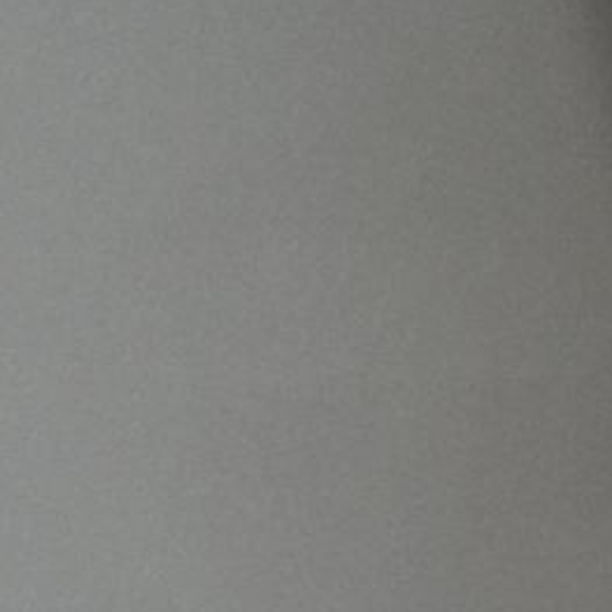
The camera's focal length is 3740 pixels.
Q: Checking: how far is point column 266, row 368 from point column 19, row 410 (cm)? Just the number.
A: 2.8
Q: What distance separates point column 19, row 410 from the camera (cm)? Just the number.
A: 42.1
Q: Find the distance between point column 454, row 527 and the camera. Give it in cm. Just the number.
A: 40.8
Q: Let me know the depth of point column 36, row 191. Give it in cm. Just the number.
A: 44.2
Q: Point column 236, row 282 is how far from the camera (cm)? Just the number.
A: 43.2
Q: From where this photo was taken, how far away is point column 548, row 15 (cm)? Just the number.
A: 45.7
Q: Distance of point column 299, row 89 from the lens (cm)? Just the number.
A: 45.1
